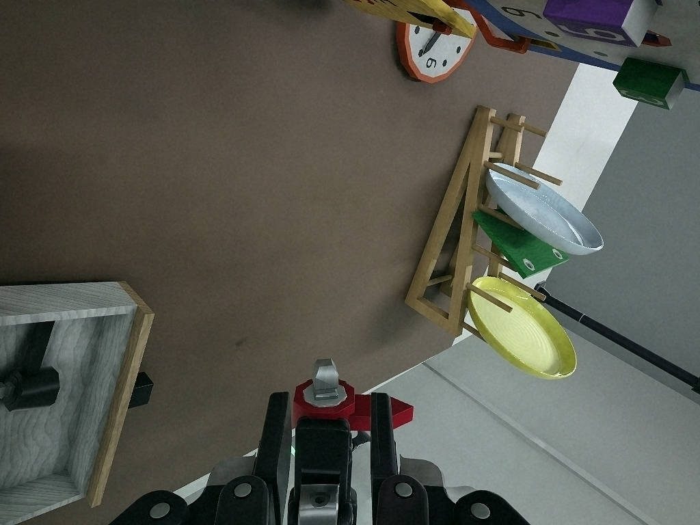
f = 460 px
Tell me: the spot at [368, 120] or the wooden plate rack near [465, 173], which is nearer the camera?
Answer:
The spot at [368, 120].
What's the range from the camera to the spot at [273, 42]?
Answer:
34.9 cm.
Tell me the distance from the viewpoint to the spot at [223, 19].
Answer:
31.4 cm.
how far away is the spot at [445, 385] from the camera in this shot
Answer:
185.6 cm.
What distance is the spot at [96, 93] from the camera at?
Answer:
28.1 cm.
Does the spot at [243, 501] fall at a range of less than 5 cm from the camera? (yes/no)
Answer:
No.
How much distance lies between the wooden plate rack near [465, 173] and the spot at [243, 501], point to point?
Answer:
58.1 cm.
